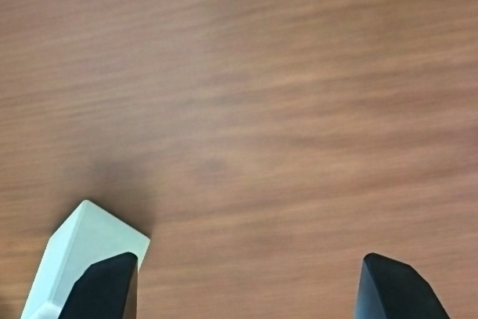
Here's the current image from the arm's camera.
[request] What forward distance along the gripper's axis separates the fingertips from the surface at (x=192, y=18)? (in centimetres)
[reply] Roughly 9.3 centimetres
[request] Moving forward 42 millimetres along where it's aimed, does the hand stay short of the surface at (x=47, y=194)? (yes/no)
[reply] Yes
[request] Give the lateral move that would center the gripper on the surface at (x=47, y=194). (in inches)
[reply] Left: 3.3 inches
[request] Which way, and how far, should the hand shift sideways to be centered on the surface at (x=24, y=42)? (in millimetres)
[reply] Left: 78 millimetres
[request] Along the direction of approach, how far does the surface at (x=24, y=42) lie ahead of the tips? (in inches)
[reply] Roughly 3.8 inches
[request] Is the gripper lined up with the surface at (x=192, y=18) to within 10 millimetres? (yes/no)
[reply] No
